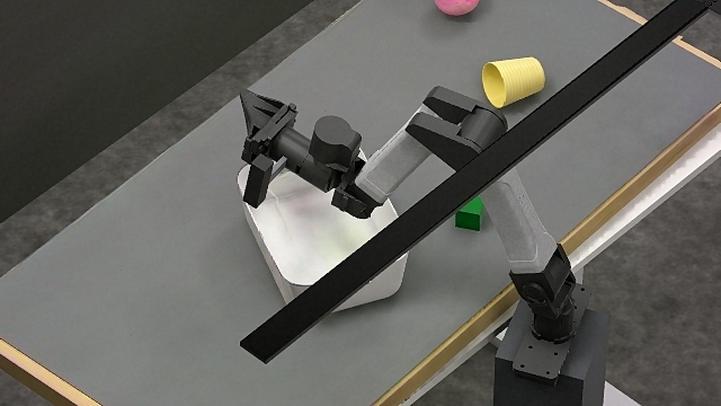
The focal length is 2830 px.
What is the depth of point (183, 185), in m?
4.54
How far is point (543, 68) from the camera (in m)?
4.73
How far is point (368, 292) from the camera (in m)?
4.33
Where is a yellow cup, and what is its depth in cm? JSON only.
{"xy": [497, 78], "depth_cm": 468.2}
